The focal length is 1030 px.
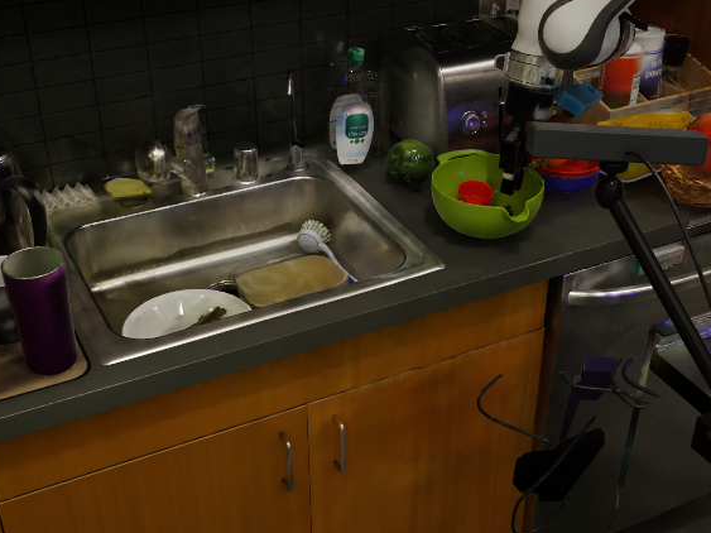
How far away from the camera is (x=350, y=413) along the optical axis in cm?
164.0

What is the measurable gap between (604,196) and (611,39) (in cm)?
51.3

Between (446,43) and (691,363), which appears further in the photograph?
(446,43)

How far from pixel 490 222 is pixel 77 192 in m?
0.74

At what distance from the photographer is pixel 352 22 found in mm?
1973

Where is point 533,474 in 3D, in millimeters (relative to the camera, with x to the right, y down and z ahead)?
(248, 290, 1429)

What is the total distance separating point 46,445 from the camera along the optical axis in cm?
140.2

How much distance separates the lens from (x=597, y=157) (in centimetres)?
100.3

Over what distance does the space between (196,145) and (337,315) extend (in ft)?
1.52

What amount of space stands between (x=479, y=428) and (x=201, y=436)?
0.53 meters

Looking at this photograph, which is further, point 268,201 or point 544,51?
point 268,201

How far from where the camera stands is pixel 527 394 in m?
1.82

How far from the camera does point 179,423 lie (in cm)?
149.1

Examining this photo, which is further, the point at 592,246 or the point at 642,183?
the point at 642,183

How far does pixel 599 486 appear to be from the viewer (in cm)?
201.9

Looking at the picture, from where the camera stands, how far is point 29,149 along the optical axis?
5.906 ft

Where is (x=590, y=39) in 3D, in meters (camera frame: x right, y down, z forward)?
(0.325, -0.314, 1.420)
